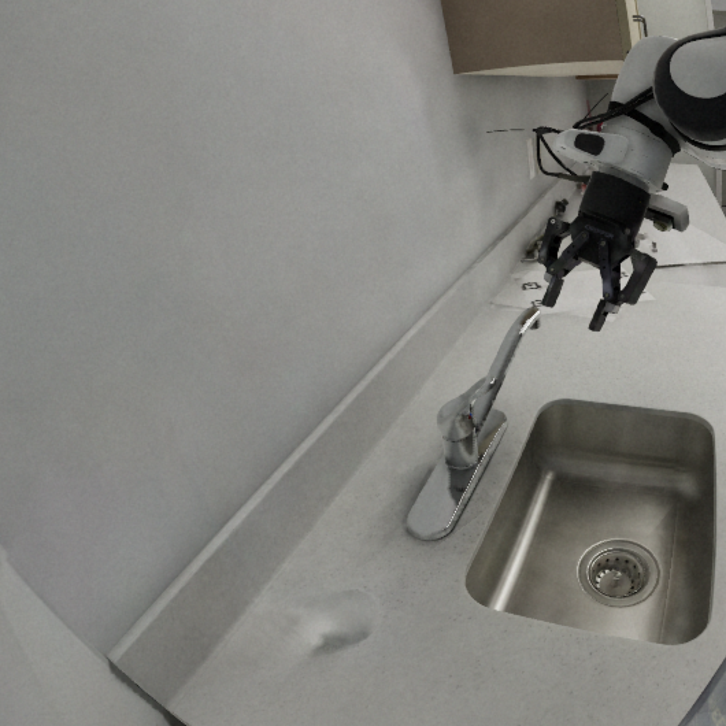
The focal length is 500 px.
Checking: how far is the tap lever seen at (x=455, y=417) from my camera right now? 557 millimetres.
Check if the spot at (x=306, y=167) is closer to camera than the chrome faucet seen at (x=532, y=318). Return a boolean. True
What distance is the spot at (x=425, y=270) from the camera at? 836 millimetres.
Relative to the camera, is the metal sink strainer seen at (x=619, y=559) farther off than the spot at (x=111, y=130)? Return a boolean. True
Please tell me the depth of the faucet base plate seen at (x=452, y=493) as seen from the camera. 582 millimetres.
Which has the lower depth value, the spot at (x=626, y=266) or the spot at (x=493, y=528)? The spot at (x=493, y=528).
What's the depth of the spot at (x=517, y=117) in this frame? 1239 millimetres.
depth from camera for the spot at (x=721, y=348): 730 millimetres.
